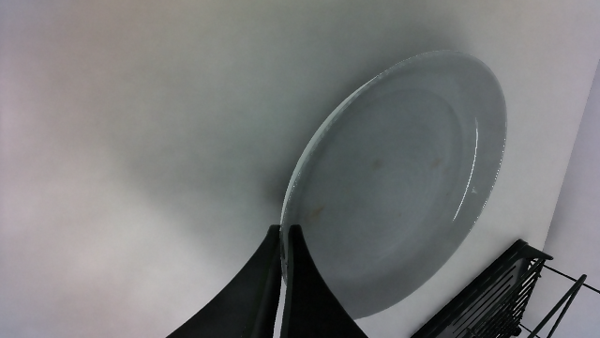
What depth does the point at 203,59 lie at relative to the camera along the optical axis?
86 mm

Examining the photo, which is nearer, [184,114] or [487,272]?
[184,114]

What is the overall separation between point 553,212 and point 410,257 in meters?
0.441

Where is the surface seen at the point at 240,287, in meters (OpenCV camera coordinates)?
(-0.019, 0.038, 0.062)

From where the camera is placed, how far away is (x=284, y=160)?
0.117 meters

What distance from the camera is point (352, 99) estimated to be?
0.081 m

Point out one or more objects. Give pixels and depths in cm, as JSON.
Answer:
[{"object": "pale grey plate", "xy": [371, 216], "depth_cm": 14.2}, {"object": "black dish rack", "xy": [469, 333], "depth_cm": 27.5}]

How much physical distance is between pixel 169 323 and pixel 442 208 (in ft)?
0.743

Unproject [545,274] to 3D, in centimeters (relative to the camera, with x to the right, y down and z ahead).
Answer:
(59.2, 25.5, 47.5)

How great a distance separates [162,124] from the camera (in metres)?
0.088

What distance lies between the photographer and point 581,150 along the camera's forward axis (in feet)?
1.000

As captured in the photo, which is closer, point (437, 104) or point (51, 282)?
point (51, 282)

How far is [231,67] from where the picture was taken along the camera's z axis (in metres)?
0.091

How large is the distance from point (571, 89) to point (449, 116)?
25.8 cm

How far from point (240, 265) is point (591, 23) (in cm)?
41.9

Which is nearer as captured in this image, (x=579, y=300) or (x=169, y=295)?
(x=169, y=295)

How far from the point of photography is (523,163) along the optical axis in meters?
0.255

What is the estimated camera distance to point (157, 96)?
8.4cm
